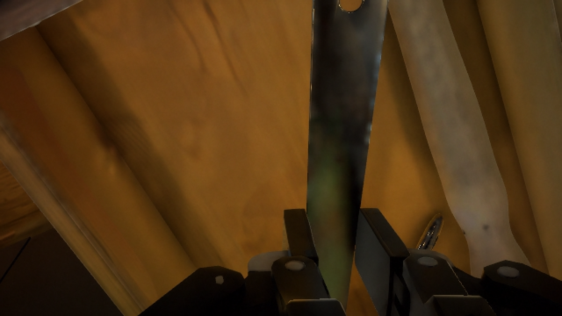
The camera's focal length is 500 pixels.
(1) Guess how far the metal utensil at (434, 228) is from the lens. Report lengths in centimetres.
Solution: Roughly 35.3 centimeters.
(2) Where along the depth axis is the rolling pin at (435, 72), counting from the camera in centimetres?
Solution: 28.2 centimeters or so.
(3) How far does the camera sit from the spot at (62, 169) in centimetres?
Solution: Depth: 25.6 centimeters.
